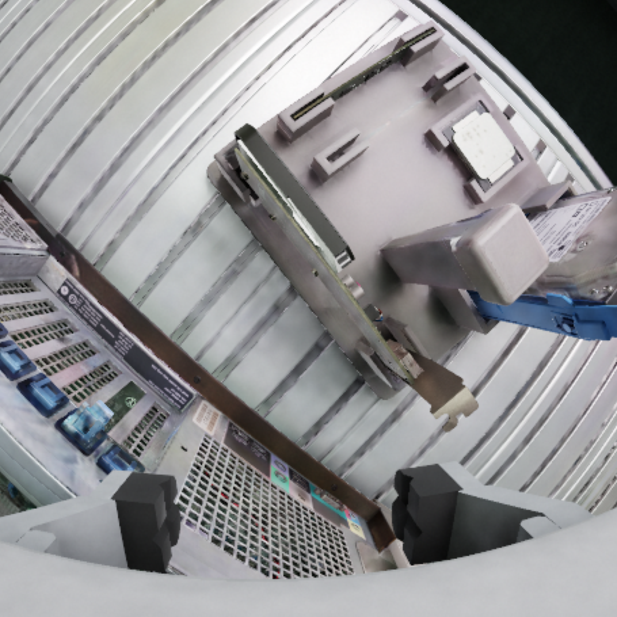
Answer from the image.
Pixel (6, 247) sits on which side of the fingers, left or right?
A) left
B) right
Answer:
A)
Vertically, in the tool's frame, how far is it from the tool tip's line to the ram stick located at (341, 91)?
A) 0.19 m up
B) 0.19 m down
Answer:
A)
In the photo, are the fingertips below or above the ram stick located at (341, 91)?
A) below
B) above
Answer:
A)
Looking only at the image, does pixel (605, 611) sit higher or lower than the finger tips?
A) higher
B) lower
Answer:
B)
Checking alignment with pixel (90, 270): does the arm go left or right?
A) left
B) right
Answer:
A)
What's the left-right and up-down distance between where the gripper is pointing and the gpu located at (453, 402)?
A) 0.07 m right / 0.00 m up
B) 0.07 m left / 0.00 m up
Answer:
A)
